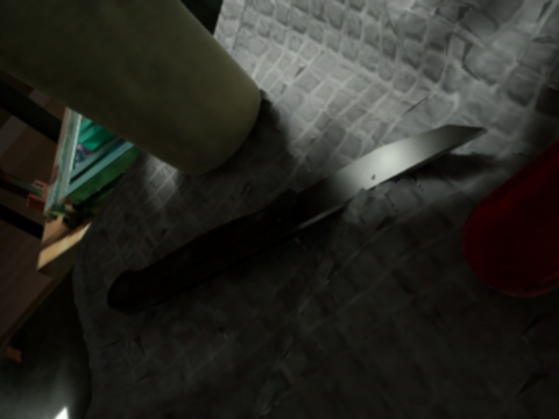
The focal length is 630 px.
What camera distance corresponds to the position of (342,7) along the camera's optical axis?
27.4 centimetres

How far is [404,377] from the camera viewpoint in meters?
0.165

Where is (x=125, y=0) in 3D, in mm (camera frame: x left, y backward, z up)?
(59, -239, 79)

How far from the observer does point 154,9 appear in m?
0.250

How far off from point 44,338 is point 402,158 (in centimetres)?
22.9

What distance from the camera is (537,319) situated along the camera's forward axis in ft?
0.524

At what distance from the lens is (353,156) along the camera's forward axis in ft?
0.812

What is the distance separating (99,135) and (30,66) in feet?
1.516

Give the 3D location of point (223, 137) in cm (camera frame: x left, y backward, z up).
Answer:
(2.6, -28.7, 3.3)

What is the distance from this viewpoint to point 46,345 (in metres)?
0.335

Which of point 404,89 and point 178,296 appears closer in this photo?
point 404,89

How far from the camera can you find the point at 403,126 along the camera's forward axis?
0.224 metres

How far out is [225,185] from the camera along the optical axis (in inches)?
11.71

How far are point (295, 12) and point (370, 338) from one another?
0.607 feet

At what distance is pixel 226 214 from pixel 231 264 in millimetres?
42

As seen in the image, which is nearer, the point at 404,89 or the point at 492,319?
the point at 492,319

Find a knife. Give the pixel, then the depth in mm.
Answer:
(408, 155), 210 mm
